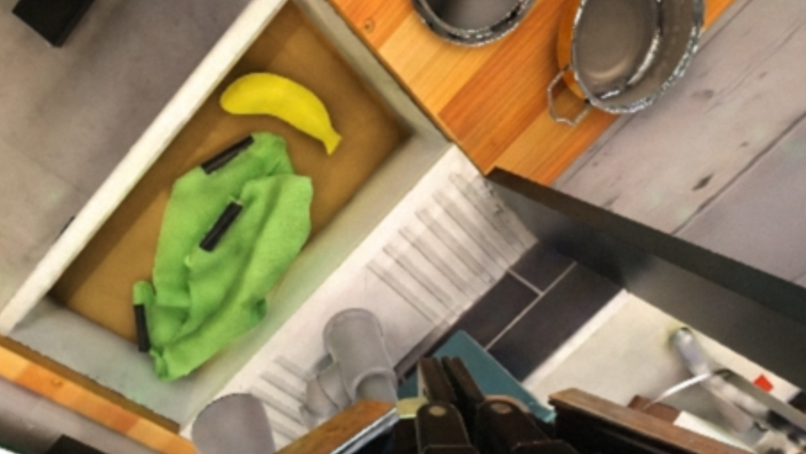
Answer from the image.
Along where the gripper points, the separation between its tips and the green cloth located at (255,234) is 22.7cm.
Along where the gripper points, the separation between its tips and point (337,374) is 14.9cm.
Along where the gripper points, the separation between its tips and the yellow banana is 21.3cm.
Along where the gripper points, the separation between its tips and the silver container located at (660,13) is 19.7cm.
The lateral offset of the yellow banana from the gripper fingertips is 8.9cm to the left.
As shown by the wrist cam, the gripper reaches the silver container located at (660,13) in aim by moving up.
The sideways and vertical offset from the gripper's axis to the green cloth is 11.3cm to the left and 2.7cm up.
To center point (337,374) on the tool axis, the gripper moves 4.2cm to the left and 6.6cm down.
